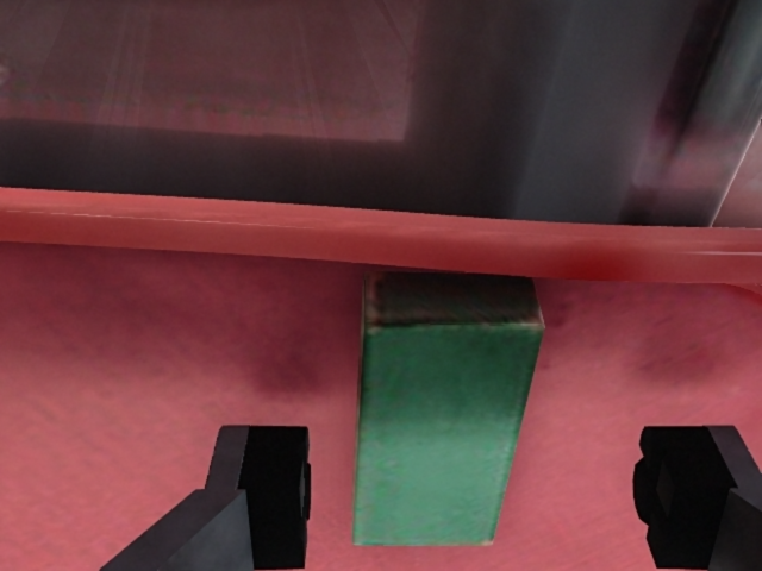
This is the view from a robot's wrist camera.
L/R of pixel [149, 4] w.r.t. gripper - Left
L/R of pixel [639, 180] w.r.t. gripper - Right
L/R of pixel [35, 455] w.r.t. gripper - Left
pixel [149, 4] vertical offset from gripper line, tool frame - 6.1 cm up
